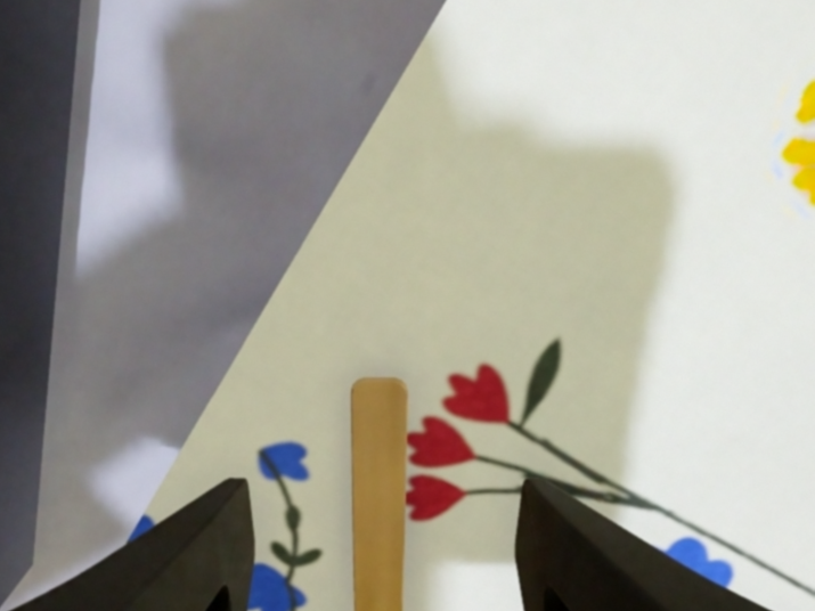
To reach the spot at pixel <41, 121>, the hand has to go left.
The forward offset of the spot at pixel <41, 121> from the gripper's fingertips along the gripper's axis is 6.1in.
